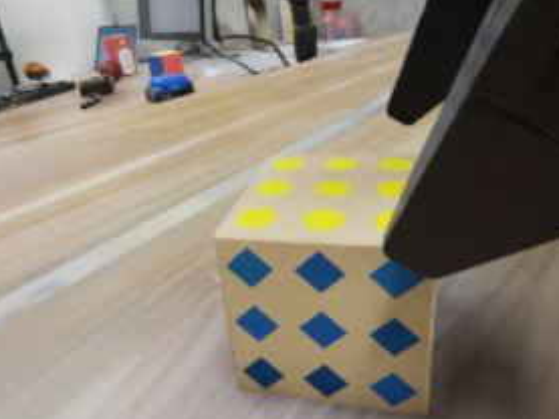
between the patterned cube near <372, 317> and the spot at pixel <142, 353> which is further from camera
the spot at pixel <142, 353>
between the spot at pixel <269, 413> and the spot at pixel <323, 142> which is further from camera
the spot at pixel <323, 142>
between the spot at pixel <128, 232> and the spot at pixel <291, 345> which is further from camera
the spot at pixel <128, 232>
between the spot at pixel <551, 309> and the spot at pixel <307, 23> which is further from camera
the spot at pixel <307, 23>
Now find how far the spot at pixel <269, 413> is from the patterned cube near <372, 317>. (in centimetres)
4.6 cm
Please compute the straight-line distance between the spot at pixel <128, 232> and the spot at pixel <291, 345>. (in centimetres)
14.1 cm
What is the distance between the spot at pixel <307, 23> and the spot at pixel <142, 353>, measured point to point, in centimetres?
79.3 cm
